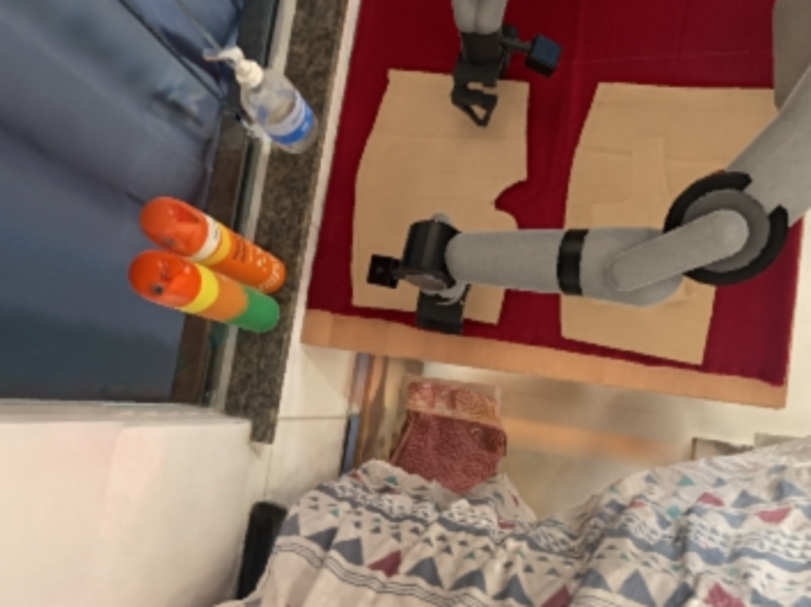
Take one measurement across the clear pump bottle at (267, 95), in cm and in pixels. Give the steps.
True span ≈ 17.5 cm
Endpoints: (227, 45), (309, 147)
Span in pixels = √((309 − 227)² + (147 − 45)²) = 131 px
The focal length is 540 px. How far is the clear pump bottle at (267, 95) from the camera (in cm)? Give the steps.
Depth = focal length × true span / span in pixels = 540 × 17.5 / 131 = 72.1 cm
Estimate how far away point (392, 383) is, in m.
1.40
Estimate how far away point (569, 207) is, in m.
0.84
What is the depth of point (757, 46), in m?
0.83
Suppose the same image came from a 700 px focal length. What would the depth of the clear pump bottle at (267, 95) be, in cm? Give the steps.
Depth = focal length × true span / span in pixels = 700 × 17.5 / 131 = 93.5 cm
